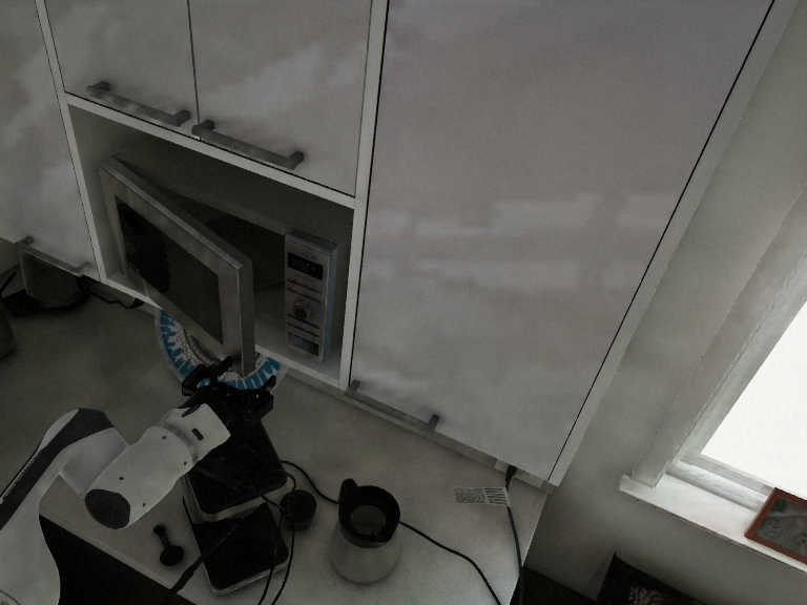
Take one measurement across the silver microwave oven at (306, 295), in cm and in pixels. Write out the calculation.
Physical size ≈ 9.0 cm
Opposite edges: (285, 294), (333, 298)
Apparent size = sqrt((333 - 285)^2 + (298 - 294)^2) = 48 px
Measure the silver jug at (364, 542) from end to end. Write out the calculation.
Physical size ≈ 21.0 cm
Opposite edges: (357, 581), (375, 486)
Apparent size = sqrt((375 - 357)^2 + (581 - 486)^2) = 97 px
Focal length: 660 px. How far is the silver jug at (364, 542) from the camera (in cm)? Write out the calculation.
Depth = focal length * physical size / apparent size = 660 * 21.0 / 97 = 142.9 cm
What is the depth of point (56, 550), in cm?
173.0
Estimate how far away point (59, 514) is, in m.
1.513
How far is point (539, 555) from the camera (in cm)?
191.9
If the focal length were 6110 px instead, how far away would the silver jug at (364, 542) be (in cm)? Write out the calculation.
Depth = focal length * physical size / apparent size = 6110 * 21.0 / 97 = 1322.8 cm
